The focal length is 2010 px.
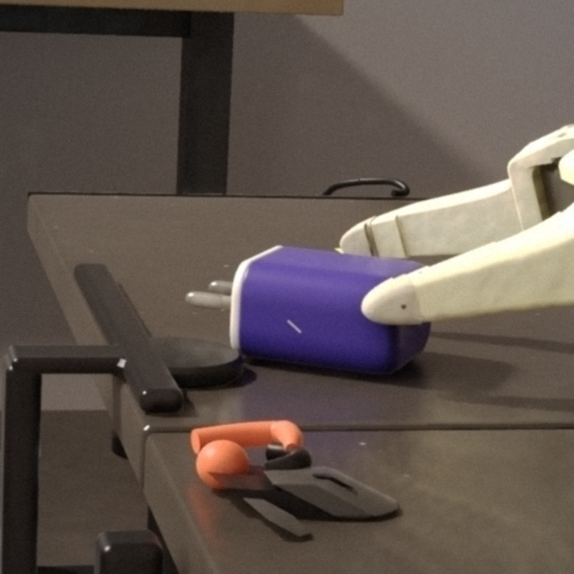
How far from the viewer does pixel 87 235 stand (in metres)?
0.77

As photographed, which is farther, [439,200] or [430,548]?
[439,200]

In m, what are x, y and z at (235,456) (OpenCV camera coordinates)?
(-0.012, 0.038, 0.456)

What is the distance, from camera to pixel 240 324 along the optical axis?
22.67 inches

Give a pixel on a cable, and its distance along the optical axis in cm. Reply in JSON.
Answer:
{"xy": [334, 187], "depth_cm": 92.9}

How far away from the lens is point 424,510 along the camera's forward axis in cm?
45.4

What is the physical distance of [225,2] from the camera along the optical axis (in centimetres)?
238.6

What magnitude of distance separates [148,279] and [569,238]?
0.20m

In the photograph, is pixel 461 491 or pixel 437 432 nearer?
pixel 461 491

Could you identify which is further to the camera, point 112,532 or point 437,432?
point 437,432

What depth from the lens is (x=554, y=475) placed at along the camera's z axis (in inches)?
19.12

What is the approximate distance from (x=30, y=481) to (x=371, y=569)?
0.17 m

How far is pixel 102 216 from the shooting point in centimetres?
80.9

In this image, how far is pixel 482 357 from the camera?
60.3 cm

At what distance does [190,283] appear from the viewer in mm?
687

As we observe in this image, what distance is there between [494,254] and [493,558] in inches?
5.51

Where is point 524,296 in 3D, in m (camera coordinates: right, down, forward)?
(0.064, 0.003, 0.547)

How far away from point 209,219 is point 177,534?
371 millimetres
